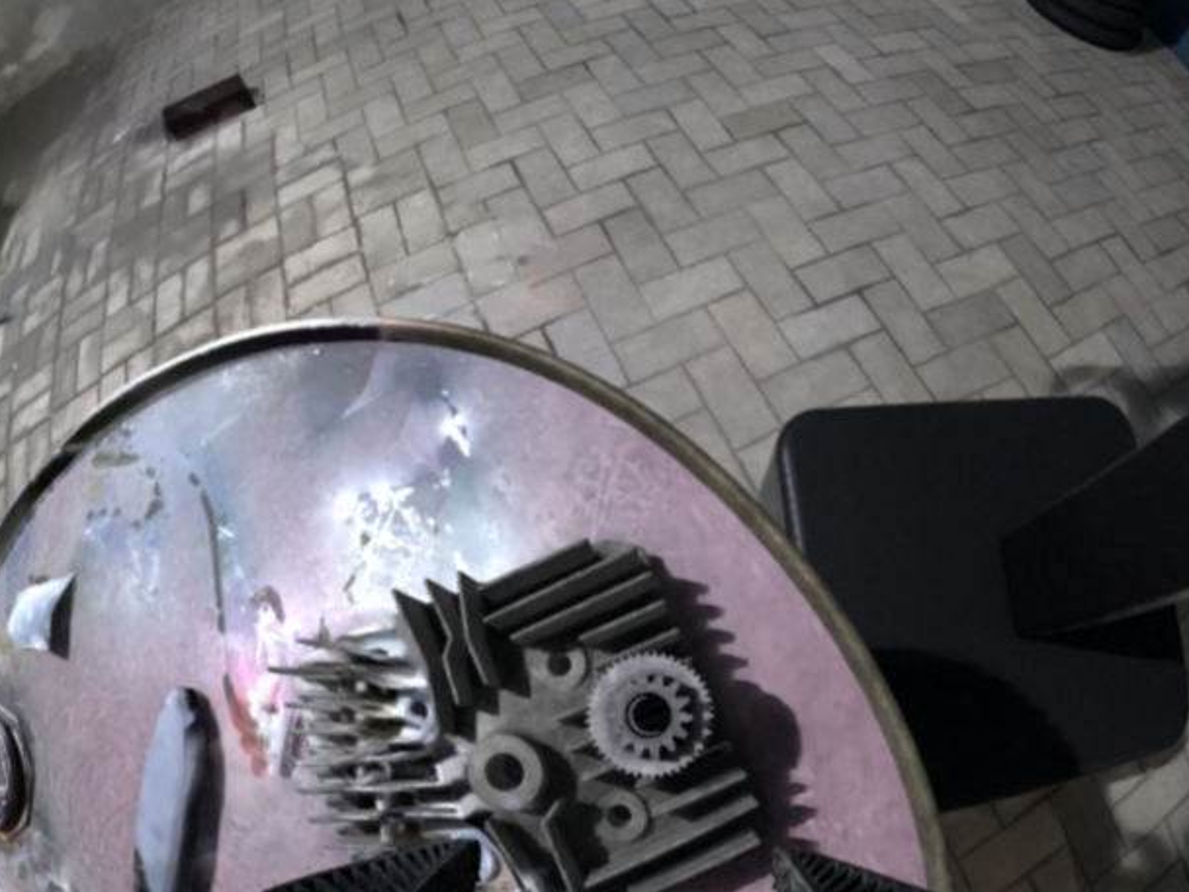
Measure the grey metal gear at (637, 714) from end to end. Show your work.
True size: about 4.0 cm
Edges: (586, 714), (713, 714)
Apparent size = 713 - 586 = 127 px
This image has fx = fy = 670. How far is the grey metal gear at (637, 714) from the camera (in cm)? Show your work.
Depth = focal length * true size / apparent size = 670 * 4.0 / 127 = 21.1 cm
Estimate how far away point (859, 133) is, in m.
1.575
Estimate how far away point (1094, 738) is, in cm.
76.9
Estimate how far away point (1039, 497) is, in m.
0.885
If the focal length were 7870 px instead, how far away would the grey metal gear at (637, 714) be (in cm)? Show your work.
Depth = focal length * true size / apparent size = 7870 * 4.0 / 127 = 247.9 cm
